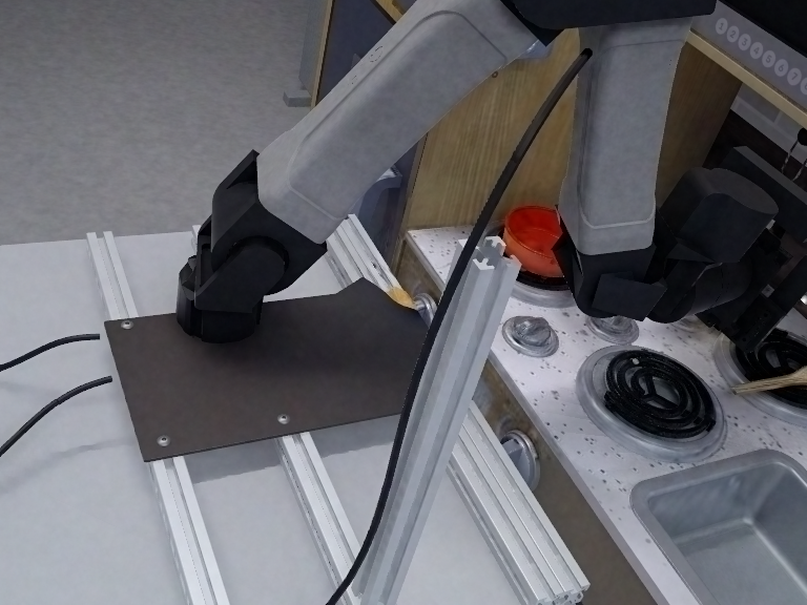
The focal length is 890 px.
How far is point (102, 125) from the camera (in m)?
2.09
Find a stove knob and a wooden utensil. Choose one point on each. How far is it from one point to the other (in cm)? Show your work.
Stove knob: at (522, 327), depth ≈ 81.1 cm
Wooden utensil: at (742, 388), depth ≈ 80.2 cm
Offset in the image plane ≈ 20.4 cm
Depth offset = 81.1 - 80.2 = 0.9 cm
Distance = sqrt(offset in the image plane^2 + depth offset^2) = sqrt(20.4^2 + 0.9^2) = 20.4 cm
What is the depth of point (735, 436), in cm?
78.4
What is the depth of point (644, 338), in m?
0.87
